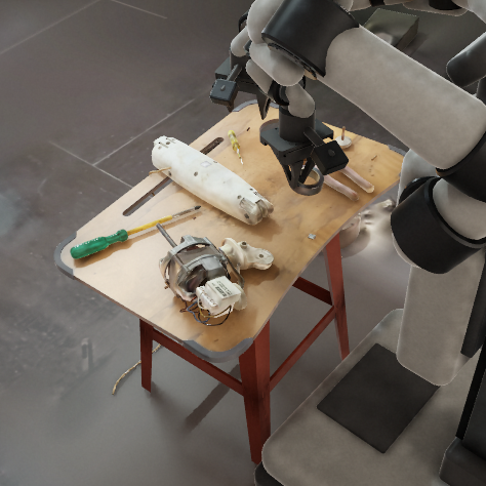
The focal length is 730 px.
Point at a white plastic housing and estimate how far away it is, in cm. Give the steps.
Pixel: (241, 204)
Edge pixels: (200, 197), (221, 164)
Span in the image = √((221 - 200)² + (197 - 164)²) = 39 px
Real span ≈ 7.1 cm
Depth = focal length · real span / span in the image = 730 · 7.1 / 39 = 132.9 cm
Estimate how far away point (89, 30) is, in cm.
294.5
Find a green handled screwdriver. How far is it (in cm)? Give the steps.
Pixel: (84, 251)
Edge pixels: (70, 254), (126, 233)
Span in the image = √((126 - 70)² + (254 - 233)²) = 60 px
Real span ≈ 10.2 cm
Depth = focal length · real span / span in the image = 730 · 10.2 / 60 = 124.1 cm
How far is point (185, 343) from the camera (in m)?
1.096
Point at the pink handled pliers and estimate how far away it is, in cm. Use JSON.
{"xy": [337, 186], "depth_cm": 130.6}
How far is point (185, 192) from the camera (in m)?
1.351
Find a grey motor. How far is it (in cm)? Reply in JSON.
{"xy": [209, 284], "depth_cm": 105.8}
